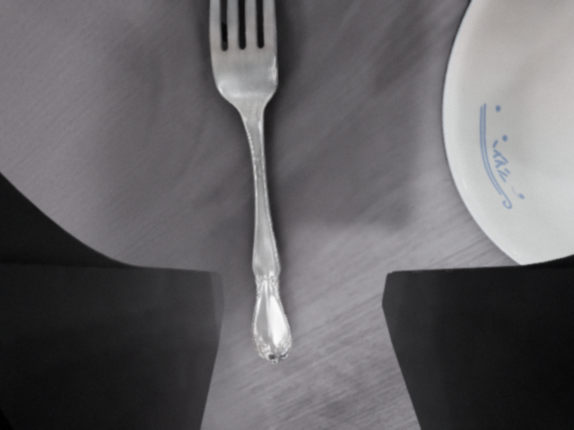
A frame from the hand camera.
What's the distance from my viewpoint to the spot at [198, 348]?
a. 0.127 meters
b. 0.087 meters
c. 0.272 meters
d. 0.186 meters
b
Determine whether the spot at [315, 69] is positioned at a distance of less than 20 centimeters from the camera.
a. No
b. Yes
b
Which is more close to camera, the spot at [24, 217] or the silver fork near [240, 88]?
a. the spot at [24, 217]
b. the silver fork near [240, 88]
a
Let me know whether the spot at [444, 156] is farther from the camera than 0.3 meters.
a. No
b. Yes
a
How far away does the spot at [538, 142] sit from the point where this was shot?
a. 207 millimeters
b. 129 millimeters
b
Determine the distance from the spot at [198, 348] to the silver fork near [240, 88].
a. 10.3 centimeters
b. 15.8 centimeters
a
